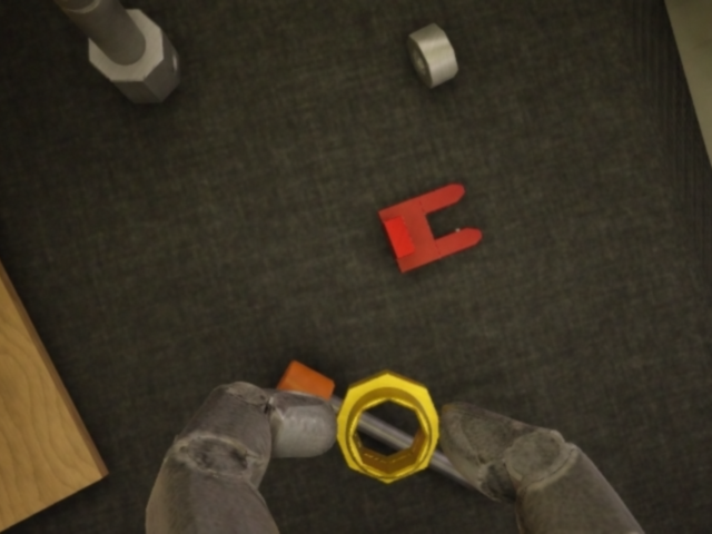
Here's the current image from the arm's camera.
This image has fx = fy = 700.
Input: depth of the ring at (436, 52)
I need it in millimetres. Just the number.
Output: 282
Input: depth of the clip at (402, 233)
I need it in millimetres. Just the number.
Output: 282
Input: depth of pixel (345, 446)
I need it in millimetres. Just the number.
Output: 178
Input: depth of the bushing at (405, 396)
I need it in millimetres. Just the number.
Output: 169
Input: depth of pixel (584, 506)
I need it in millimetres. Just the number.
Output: 138
